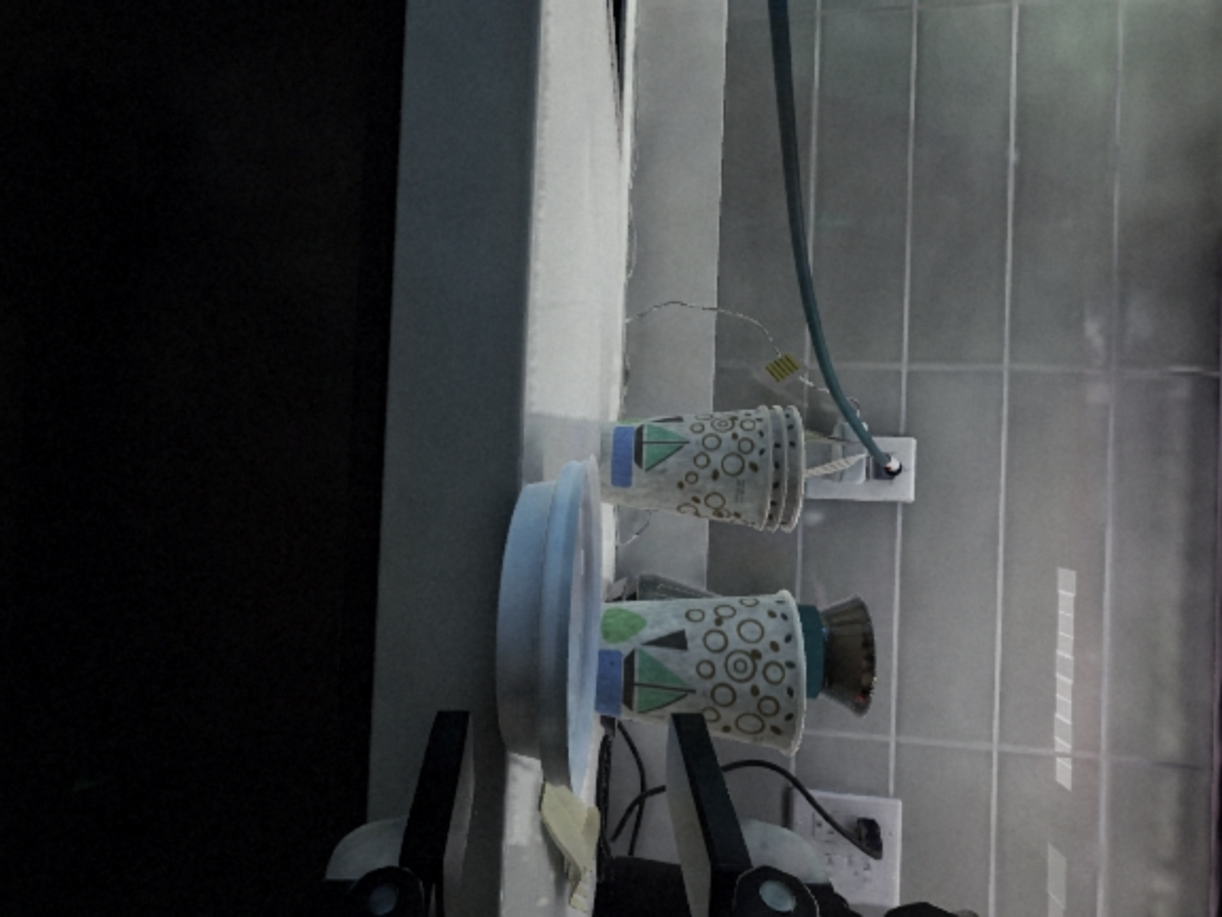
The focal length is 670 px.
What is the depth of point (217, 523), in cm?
19.4
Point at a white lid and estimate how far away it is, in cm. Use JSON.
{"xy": [546, 695], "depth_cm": 15.1}
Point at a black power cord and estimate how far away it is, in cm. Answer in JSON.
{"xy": [607, 852], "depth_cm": 57.5}
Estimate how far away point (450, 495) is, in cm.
18.5
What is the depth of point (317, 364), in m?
0.19
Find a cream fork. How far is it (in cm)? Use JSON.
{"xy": [567, 835], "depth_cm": 26.5}
